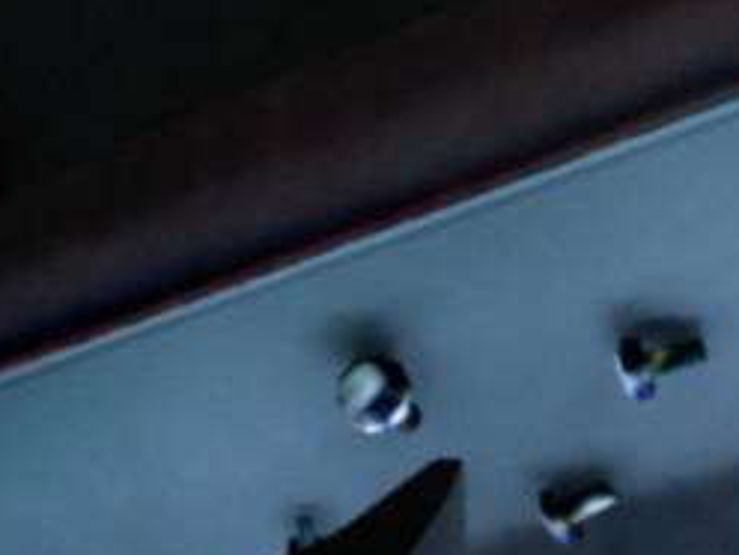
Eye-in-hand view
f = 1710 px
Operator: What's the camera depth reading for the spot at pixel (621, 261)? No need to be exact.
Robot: About 22 cm
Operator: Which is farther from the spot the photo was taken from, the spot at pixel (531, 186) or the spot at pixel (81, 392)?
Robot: The spot at pixel (81, 392)
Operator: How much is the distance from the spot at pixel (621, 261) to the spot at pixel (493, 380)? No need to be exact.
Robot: About 3 cm
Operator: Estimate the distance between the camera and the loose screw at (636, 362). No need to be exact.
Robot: About 22 cm
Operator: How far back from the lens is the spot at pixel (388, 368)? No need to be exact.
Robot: About 23 cm
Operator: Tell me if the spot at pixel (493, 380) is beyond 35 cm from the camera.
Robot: No
